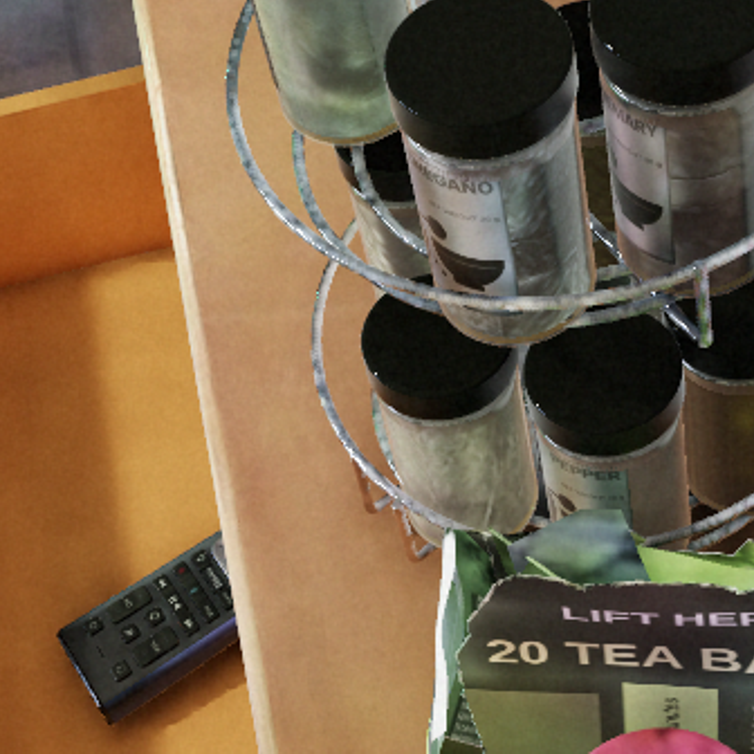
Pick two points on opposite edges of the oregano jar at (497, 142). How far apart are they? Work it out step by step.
Real span ≈ 4.2 cm
Edges: (406, 151), (578, 135)
Span in pixels = √((578 − 406)² + (151 − 135)²) = 173 px
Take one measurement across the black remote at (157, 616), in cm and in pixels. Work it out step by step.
Real span ≈ 4.8 cm
Edges: (137, 583), (192, 672)
Span in pixels = √((192 − 137)² + (672 − 583)²) = 105 px
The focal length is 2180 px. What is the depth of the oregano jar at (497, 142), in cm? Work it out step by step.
Depth = focal length × real span ÷ span in pixels = 2180 × 4.2 ÷ 173 = 52.9 cm
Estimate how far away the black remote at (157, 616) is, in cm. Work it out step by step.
Depth = focal length × real span ÷ span in pixels = 2180 × 4.8 ÷ 105 = 99.7 cm
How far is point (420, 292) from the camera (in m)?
0.552
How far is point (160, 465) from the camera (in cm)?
104.5
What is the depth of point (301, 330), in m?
0.768
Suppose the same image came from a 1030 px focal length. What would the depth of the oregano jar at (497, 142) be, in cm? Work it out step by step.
Depth = focal length × real span ÷ span in pixels = 1030 × 4.2 ÷ 173 = 25.0 cm
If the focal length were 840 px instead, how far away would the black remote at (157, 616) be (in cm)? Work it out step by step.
Depth = focal length × real span ÷ span in pixels = 840 × 4.8 ÷ 105 = 38.4 cm
